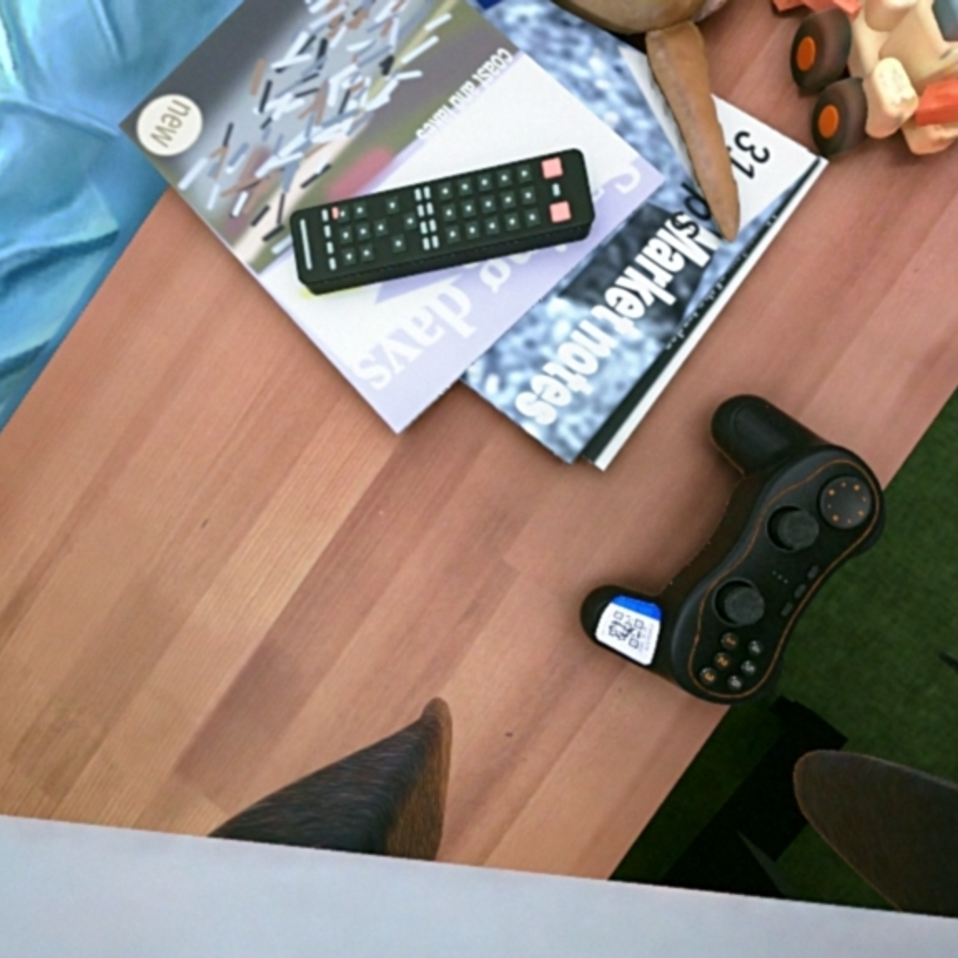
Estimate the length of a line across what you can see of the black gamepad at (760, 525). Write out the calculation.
Real span ≈ 13.7 cm
Endpoints: (657, 675), (822, 437)
Apparent span = √((822 - 657)² + (675 - 437)²) = 290 px
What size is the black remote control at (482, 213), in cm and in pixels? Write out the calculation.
Real span ≈ 16.0 cm
Endpoints: (294, 254), (590, 191)
Apparent span = √((590 - 294)² + (254 - 191)²) = 303 px
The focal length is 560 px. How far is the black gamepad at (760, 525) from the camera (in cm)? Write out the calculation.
Distance from the camera = focal length · real span / apparent span = 560 · 13.7 / 290 = 26.5 cm
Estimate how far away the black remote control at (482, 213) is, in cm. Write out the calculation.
Distance from the camera = focal length · real span / apparent span = 560 · 16.0 / 303 = 29.6 cm
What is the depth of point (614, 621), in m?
0.282
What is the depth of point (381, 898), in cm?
4.0
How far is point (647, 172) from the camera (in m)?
0.307
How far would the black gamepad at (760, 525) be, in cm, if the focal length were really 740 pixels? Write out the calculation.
Distance from the camera = focal length · real span / apparent span = 740 · 13.7 / 290 = 35.0 cm
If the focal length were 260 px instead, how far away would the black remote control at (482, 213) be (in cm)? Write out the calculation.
Distance from the camera = focal length · real span / apparent span = 260 · 16.0 / 303 = 13.7 cm
